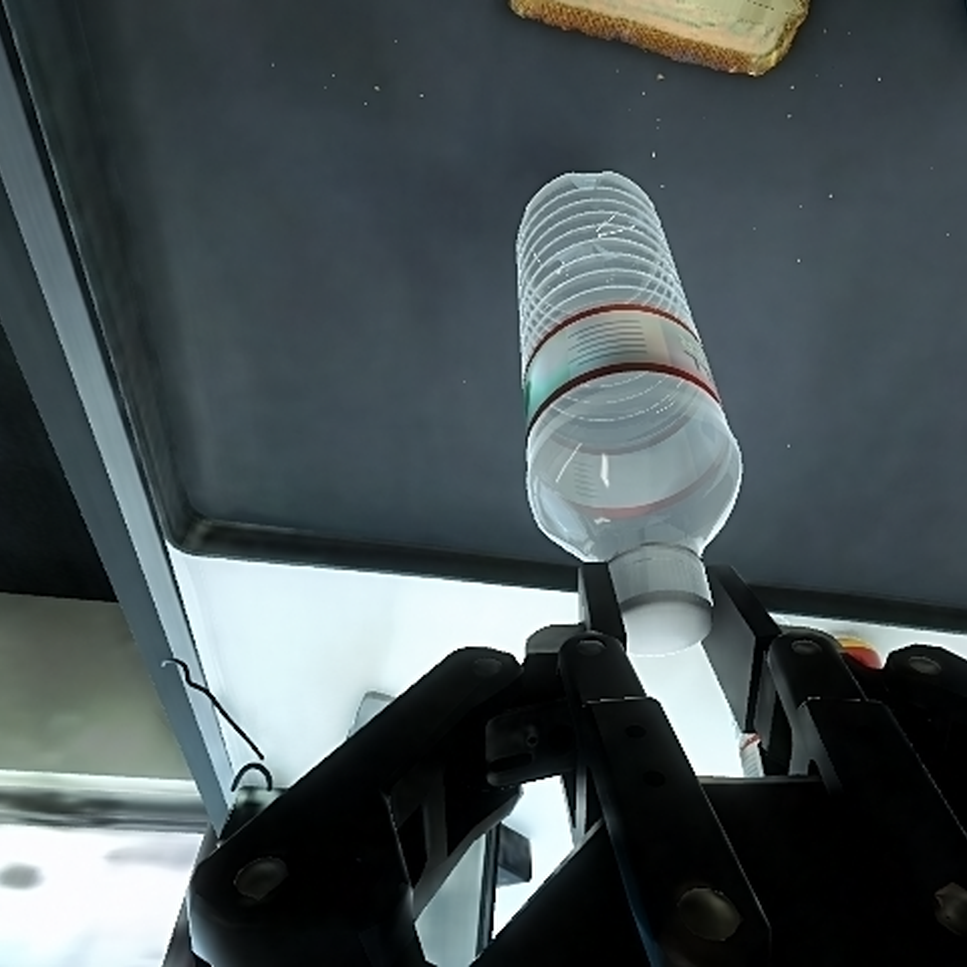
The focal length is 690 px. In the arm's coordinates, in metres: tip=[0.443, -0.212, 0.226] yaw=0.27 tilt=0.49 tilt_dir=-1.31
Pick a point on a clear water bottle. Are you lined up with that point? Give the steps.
Clear water bottle: at (627, 353)
Spot straight below the gripper: (605, 251)
Gap right in the picture ≈ -0.005 m (measured in the arm's xy plane; from this camera angle, the point appears right of the landing spot)
Gap up in the picture ≈ 0.032 m (measured in the arm's xy plane; from this camera angle, the point appears below the landing spot)
Picture right, in the arm's axes = (cos(yaw), sin(yaw)) = (cos(0.27), sin(0.27)) = (0.964, 0.267)
Picture up, in the arm's axes = (-sin(yaw), cos(yaw)) = (-0.267, 0.964)
Move = gap right × picture right + gap up × picture up = -0.005 × (0.964, 0.267) + 0.032 × (-0.267, 0.964) = (-0.013, 0.030) m
Target = tip + move = (0.443, -0.212) + (-0.013, 0.030) = (0.430, -0.182) m
Distance to move = √((-0.013)² + 0.030²) = 0.033 m
Lined up (within 0.02 m)? 0.033 ≥ 0.02, so no
